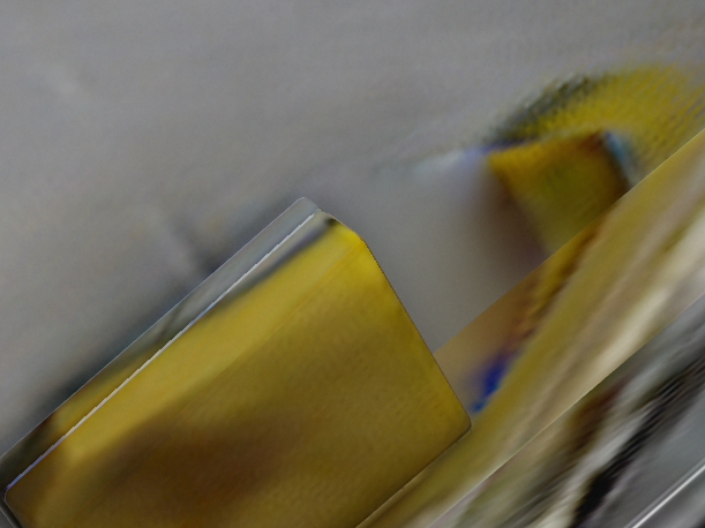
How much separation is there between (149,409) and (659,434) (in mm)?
112

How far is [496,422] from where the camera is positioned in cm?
68.5

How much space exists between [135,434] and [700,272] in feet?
0.46

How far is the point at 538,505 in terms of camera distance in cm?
66.1

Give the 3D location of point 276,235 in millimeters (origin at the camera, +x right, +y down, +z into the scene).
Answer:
(-17, -6, 662)

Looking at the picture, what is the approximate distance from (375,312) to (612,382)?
0.06 meters

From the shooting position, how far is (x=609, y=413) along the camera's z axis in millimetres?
670

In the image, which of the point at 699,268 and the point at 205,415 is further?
the point at 699,268

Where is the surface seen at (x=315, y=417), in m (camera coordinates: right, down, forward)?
(-0.008, 0.034, 0.660)

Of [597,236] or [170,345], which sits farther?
[597,236]

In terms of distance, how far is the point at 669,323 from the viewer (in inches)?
26.83

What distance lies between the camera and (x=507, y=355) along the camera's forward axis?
0.70 m

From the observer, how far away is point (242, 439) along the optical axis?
652 millimetres

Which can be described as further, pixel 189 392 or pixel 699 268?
pixel 699 268

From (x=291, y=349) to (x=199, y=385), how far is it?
0.072 ft

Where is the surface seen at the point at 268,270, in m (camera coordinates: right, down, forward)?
(-0.018, 0.001, 0.655)

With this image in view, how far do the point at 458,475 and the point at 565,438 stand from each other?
0.03m

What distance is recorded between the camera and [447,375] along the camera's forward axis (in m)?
0.70

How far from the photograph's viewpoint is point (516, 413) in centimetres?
68.4

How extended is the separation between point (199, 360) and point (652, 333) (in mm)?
107

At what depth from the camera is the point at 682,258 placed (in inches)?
27.42
